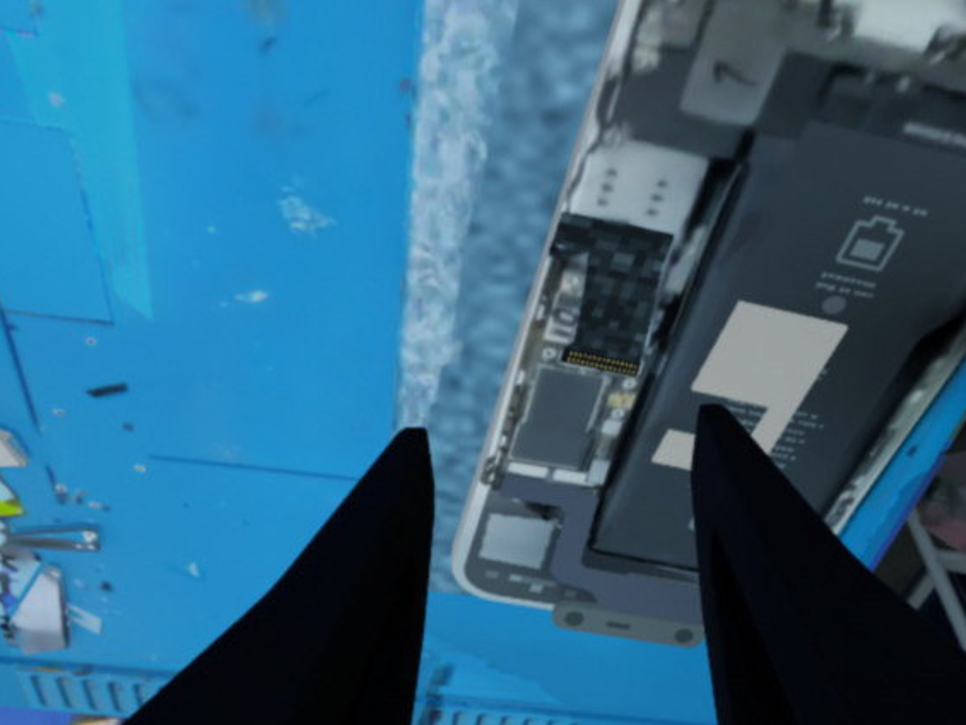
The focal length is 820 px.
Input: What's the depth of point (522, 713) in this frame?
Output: 22.2 cm
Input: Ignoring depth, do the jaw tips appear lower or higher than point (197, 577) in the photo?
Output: higher
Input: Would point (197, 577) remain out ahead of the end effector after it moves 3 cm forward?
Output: yes
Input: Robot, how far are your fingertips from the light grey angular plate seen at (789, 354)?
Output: 4.5 cm
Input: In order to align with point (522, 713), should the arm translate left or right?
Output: left
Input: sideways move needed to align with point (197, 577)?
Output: left: 8.5 cm
